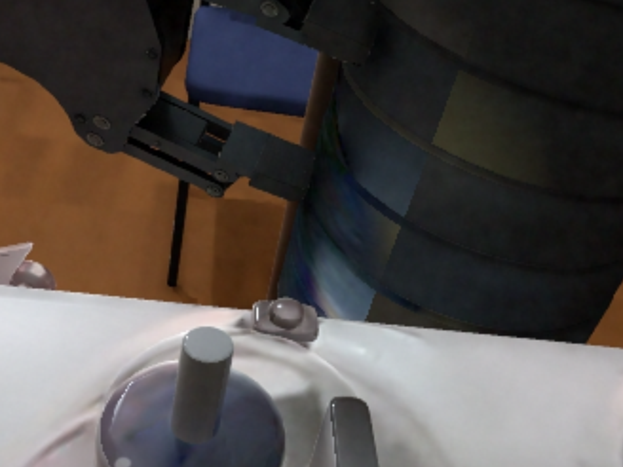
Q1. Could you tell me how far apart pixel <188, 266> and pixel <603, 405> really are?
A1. roughly 160.1 cm

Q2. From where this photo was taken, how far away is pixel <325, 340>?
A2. roughly 11.4 cm

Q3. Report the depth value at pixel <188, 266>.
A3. roughly 168.5 cm

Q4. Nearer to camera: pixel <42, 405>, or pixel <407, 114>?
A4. pixel <42, 405>

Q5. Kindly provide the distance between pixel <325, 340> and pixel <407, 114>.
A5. roughly 10.4 cm

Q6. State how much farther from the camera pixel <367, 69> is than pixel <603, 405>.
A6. roughly 9.9 cm

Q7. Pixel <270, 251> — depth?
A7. roughly 178.4 cm

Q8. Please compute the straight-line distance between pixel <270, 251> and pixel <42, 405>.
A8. roughly 168.9 cm

